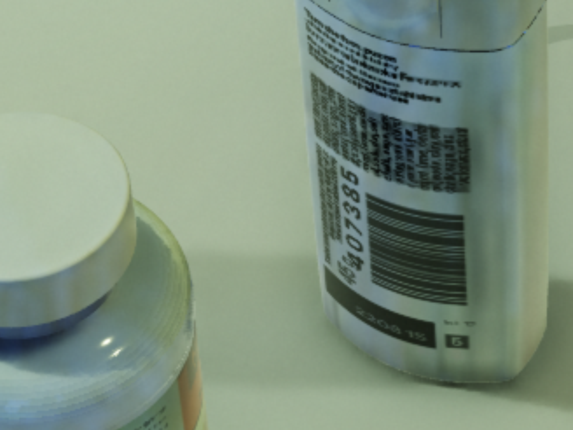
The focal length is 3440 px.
Where along the depth axis is the white container at pixel <407, 179>, counting from the camera?
[A] 37.4 centimeters [B] 62.9 centimeters [C] 22.3 centimeters [D] 13.2 centimeters
B
How far away does point <14, 240> sit from the point where this was shot?
[A] 57.1 centimeters [B] 158.2 centimeters [C] 95.0 centimeters [D] 34.3 centimeters
A
How far off is point <147, 9> from whoever took this picture?
[A] 270.2 centimeters [B] 74.8 centimeters [C] 142.1 centimeters
B
I need the actual distance from point <416, 121> to point <301, 110>, not the on-screen one.
[A] 6.9 centimeters [B] 10.9 centimeters
B
What's the depth to point <416, 121>?
[A] 130.8 centimeters [B] 29.1 centimeters [C] 277.3 centimeters [D] 61.7 centimeters
D
Tell me how far into the scene point <301, 110> sits, measured from the camera.
[A] 45.1 centimeters [B] 72.4 centimeters [C] 28.1 centimeters [D] 17.5 centimeters
B
